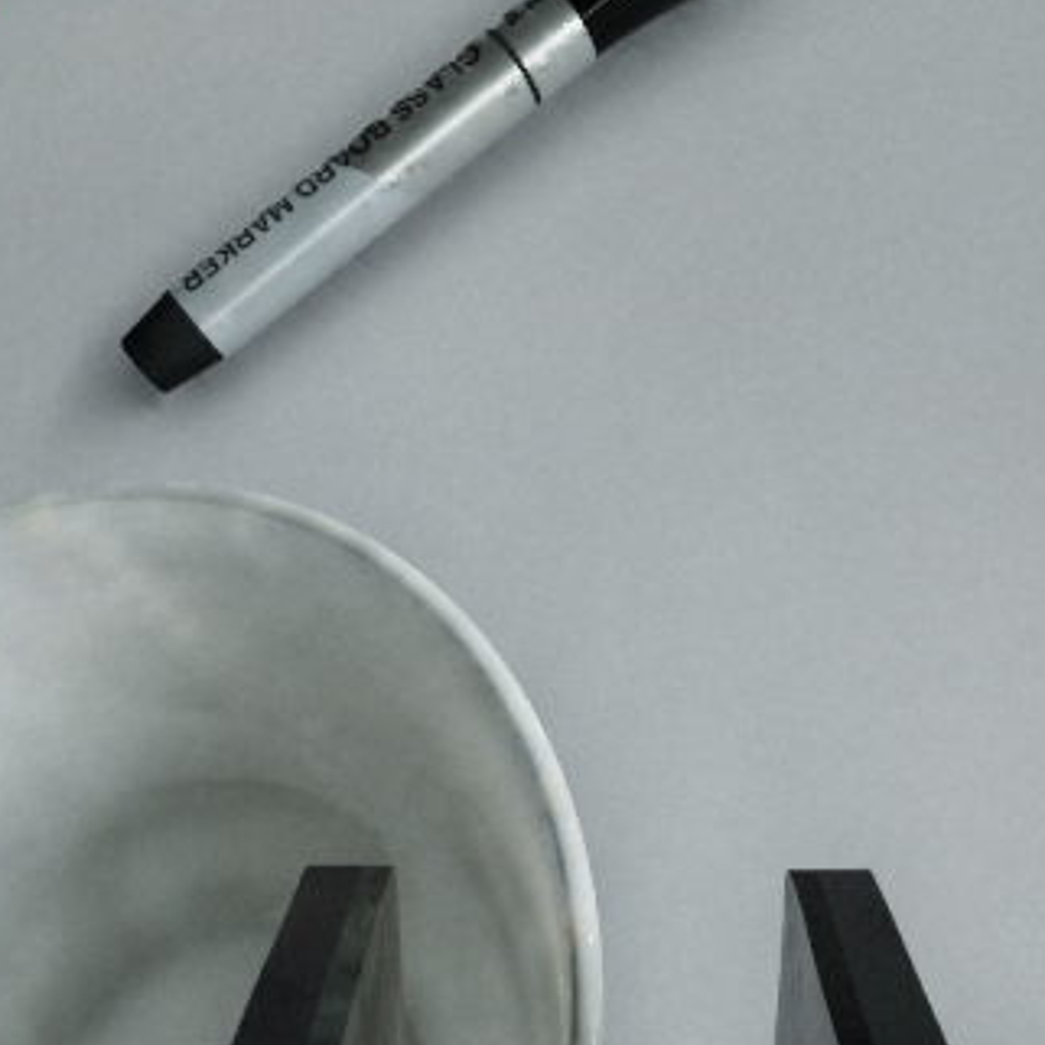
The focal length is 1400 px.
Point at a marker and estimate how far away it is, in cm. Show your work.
Position in the image: (245, 294)
Endpoints: (140, 370), (575, 16)
Size in the image = √((575 - 140)² + (370 - 16)²) = 561 px
Actual size ≈ 9.7 cm
Distance = focal length × actual size / size in the image = 1400 × 9.7 / 561 = 24.2 cm
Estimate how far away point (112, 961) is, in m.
0.188
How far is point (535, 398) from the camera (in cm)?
22.9
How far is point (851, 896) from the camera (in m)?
0.113
